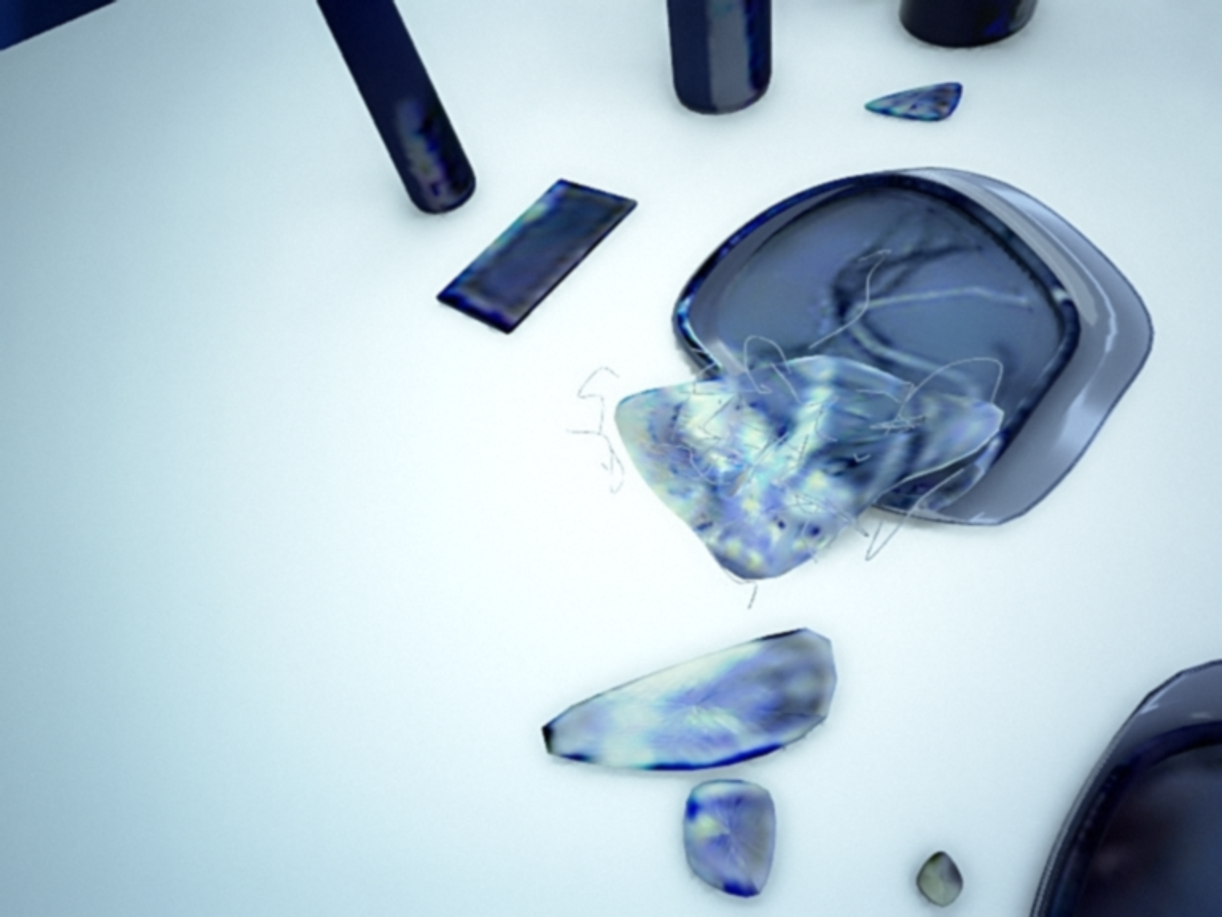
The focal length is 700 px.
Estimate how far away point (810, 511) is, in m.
0.241
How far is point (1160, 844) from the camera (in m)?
0.185
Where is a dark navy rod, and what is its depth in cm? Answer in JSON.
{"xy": [439, 174], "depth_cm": 34.7}
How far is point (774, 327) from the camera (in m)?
0.290
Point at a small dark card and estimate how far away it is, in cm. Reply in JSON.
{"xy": [521, 255], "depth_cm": 33.6}
